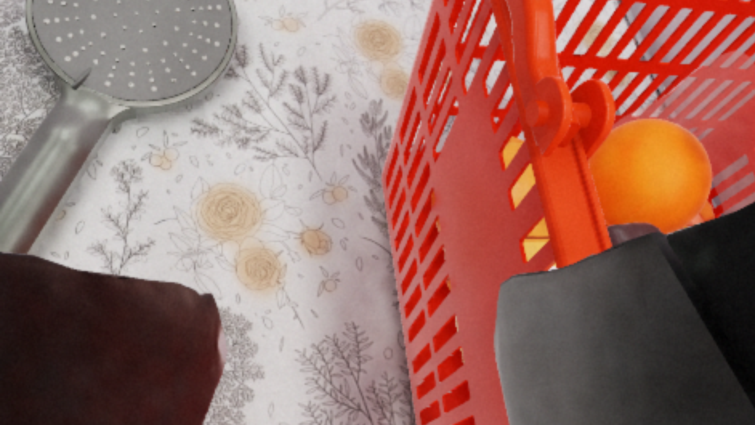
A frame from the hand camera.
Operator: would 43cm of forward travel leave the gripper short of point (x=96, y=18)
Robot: no
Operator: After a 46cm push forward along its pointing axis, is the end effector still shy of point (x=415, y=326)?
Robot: no
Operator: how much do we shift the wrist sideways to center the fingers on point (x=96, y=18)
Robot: 18.2cm left
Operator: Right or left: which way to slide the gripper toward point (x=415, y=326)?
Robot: right
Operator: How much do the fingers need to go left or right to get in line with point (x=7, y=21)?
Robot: 24.6cm left
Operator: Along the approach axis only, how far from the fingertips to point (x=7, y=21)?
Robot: 33.3cm
